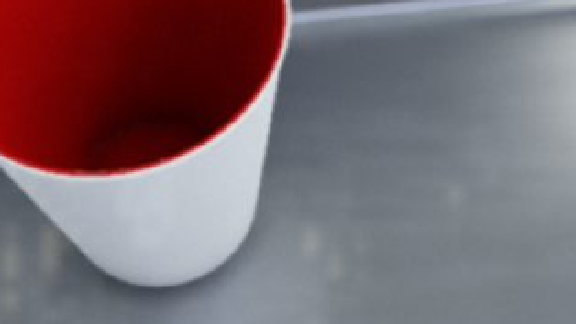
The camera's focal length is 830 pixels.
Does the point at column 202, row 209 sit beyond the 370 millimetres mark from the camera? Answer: No
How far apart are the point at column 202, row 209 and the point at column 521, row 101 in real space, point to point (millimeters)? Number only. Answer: 151
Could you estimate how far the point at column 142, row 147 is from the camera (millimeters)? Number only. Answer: 307
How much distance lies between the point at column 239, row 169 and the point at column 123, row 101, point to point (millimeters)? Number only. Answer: 94
